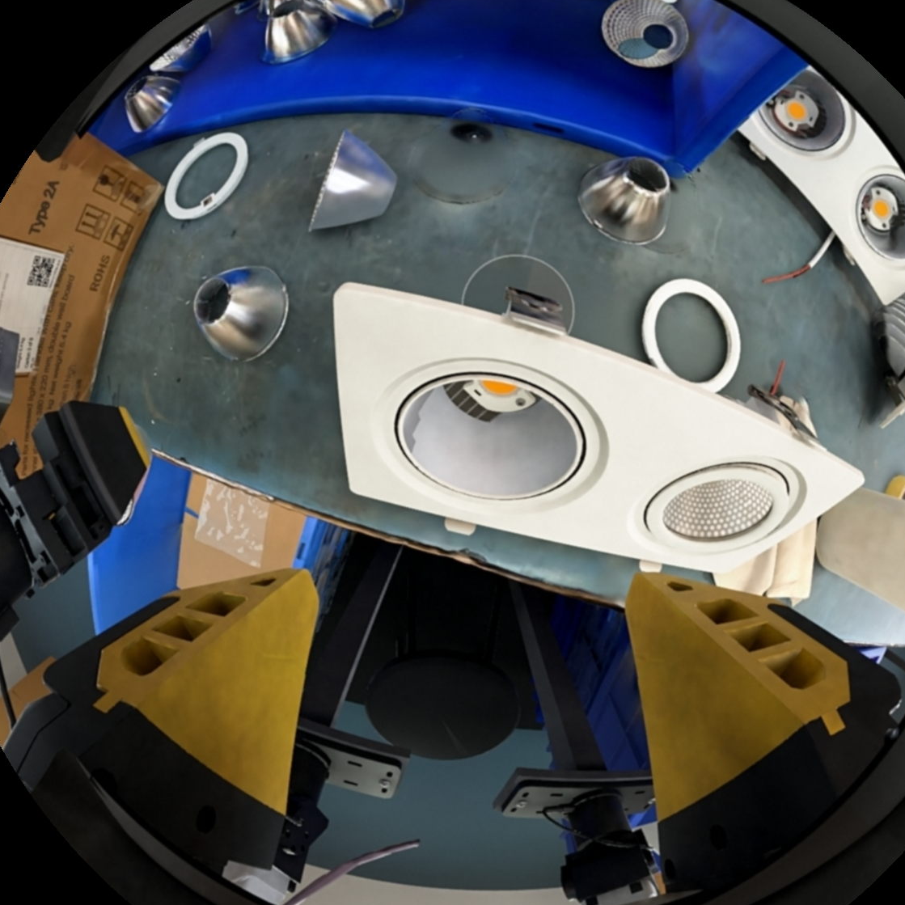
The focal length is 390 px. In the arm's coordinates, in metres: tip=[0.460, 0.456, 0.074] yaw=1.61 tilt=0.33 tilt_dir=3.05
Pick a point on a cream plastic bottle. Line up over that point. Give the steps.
Cream plastic bottle: at (898, 549)
Going straight down, the gripper lands at: (465, 482)
Gap right in the image ≈ 0.357 m
Gap up in the image ≈ -0.048 m
Image right, in the arm's axes = (cos(yaw), sin(yaw)) = (cos(1.61), sin(1.61)) = (-0.039, 0.999)
Image up, in the arm's axes = (-sin(yaw), cos(yaw)) = (-0.999, -0.039)
Move = gap right * image right + gap up * image up = 0.357 * (-0.039, 0.999) + (-0.048) * (-0.999, -0.039) = (0.034, 0.359) m
New position = tip + move = (0.460, 0.456) + (0.034, 0.359) = (0.494, 0.815) m
Length of the move = sqrt(0.034^2 + 0.359^2) = 0.361 m
Lined up already (within 0.02 m)? 0.361 >= 0.02, so no
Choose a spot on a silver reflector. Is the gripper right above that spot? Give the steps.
Silver reflector: at (626, 205)
Going straight down, the gripper lands at: (465, 482)
Gap right in the image ≈ 0.105 m
Gap up in the image ≈ 0.187 m
Image right, in the arm's axes = (cos(yaw), sin(yaw)) = (cos(1.61), sin(1.61)) = (-0.039, 0.999)
Image up, in the arm's axes = (-sin(yaw), cos(yaw)) = (-0.999, -0.039)
Move = gap right * image right + gap up * image up = 0.105 * (-0.039, 0.999) + 0.187 * (-0.999, -0.039) = (-0.191, 0.098) m
New position = tip + move = (0.460, 0.456) + (-0.191, 0.098) = (0.269, 0.554) m
Length of the move = sqrt((-0.191)^2 + 0.098^2) = 0.215 m
Lined up (within 0.02 m)? 0.215 >= 0.02, so no
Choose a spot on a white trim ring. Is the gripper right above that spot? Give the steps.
White trim ring: at (242, 165)
Going straight down, the gripper lands at: (465, 482)
Gap right in the image ≈ -0.186 m
Gap up in the image ≈ 0.253 m
Image right, in the arm's axes = (cos(yaw), sin(yaw)) = (cos(1.61), sin(1.61)) = (-0.039, 0.999)
Image up, in the arm's axes = (-sin(yaw), cos(yaw)) = (-0.999, -0.039)
Move = gap right * image right + gap up * image up = -0.186 * (-0.039, 0.999) + 0.253 * (-0.999, -0.039) = (-0.245, -0.196) m
New position = tip + move = (0.460, 0.456) + (-0.245, -0.196) = (0.215, 0.260) m
Length of the move = sqrt((-0.245)^2 + (-0.196)^2) = 0.314 m
Lined up (within 0.02 m)? 0.314 >= 0.02, so no
